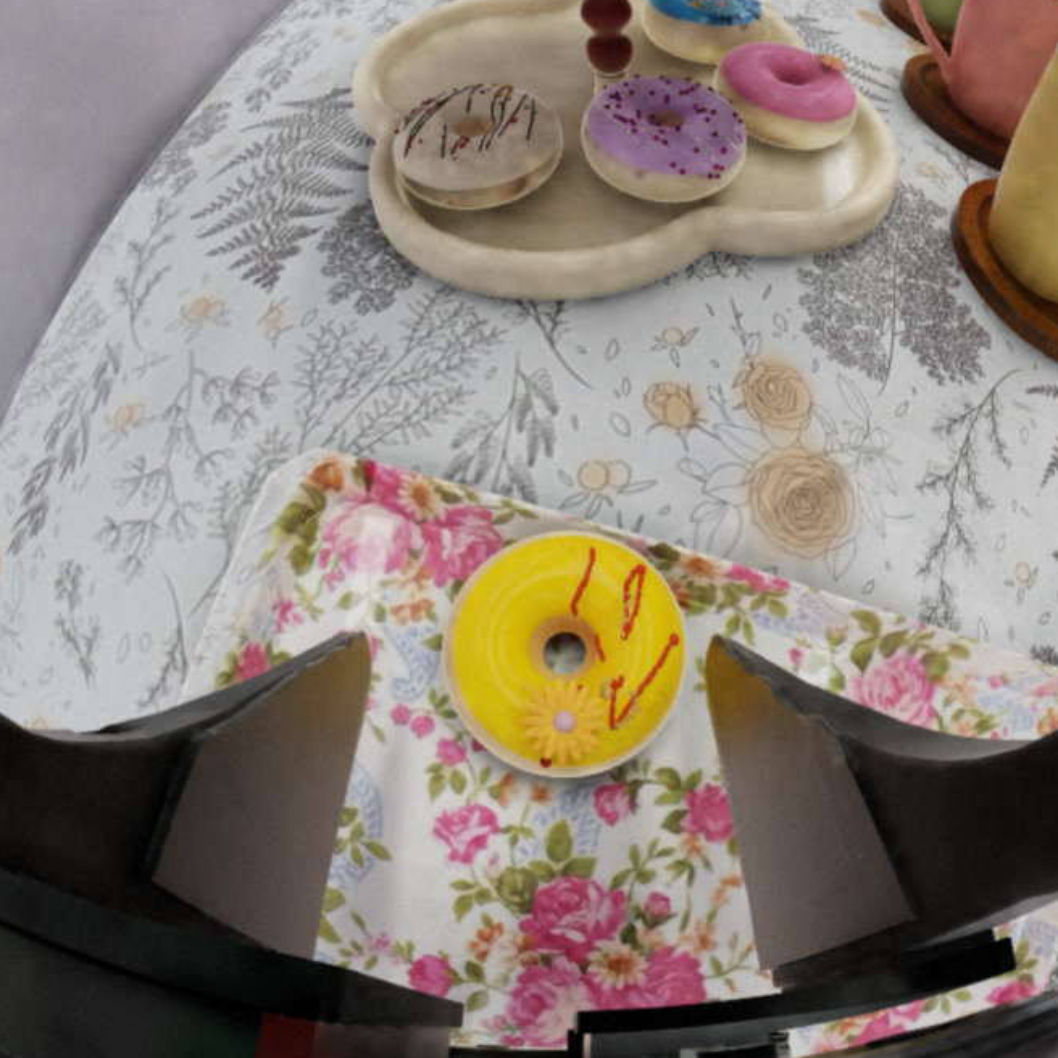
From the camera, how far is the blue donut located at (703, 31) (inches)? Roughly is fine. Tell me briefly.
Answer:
It's 10 inches away.
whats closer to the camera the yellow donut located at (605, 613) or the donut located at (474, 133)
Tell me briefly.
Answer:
Pretty sure it's the yellow donut.
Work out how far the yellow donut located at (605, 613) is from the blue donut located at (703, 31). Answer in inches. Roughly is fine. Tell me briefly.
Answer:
12 inches
